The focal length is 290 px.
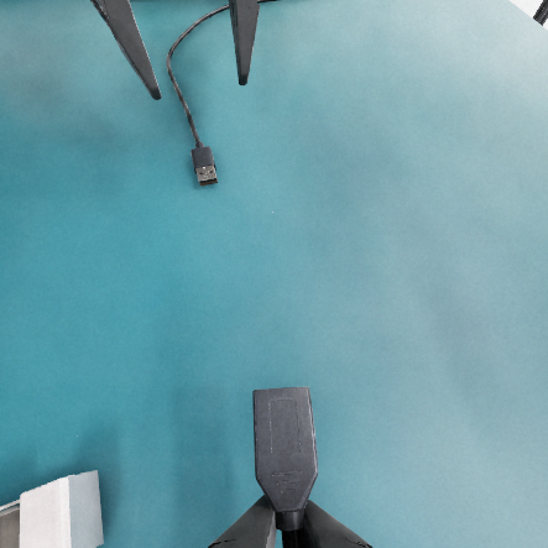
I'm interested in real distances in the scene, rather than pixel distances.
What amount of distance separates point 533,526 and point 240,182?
217mm

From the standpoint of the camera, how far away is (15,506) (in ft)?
0.328

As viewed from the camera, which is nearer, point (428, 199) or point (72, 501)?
point (72, 501)

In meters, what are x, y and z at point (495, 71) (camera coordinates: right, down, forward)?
(0.193, -0.175, 0.262)

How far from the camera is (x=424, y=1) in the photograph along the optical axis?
1.081ft

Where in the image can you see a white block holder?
(35, 525)

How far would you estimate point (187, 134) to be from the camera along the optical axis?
0.719ft

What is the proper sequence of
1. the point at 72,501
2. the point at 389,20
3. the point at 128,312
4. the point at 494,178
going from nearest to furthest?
1. the point at 72,501
2. the point at 128,312
3. the point at 494,178
4. the point at 389,20

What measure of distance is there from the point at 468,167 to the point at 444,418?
16.7 centimetres

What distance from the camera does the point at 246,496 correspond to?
11.0 centimetres

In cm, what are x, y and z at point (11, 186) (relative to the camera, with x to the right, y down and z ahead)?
(-17.2, -5.7, 19.3)

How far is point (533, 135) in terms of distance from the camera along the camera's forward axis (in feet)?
0.718

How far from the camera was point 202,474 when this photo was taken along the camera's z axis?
113 mm

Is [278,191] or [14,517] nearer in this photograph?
[14,517]

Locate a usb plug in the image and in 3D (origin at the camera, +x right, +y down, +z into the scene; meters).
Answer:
(205,155), at (-0.045, -0.078, 0.197)

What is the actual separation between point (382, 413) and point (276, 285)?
0.260 feet

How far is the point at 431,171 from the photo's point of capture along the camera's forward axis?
200mm

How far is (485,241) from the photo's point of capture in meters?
0.171

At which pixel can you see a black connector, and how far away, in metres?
[276,476], 0.075 metres

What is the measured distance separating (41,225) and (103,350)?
9.6 centimetres
